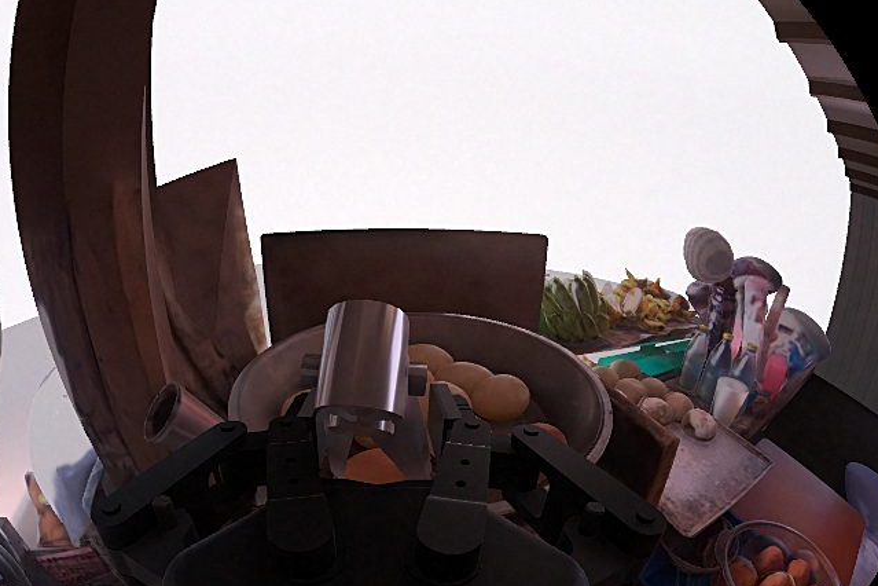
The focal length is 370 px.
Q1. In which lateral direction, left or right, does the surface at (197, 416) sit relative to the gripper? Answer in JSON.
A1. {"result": "left"}

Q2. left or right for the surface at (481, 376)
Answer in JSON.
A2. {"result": "right"}

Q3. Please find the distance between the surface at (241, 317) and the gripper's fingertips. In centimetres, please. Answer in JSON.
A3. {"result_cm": 34.3}

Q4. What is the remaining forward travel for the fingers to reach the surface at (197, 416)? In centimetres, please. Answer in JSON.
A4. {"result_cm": 4.0}

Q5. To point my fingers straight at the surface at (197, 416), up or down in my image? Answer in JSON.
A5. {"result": "down"}

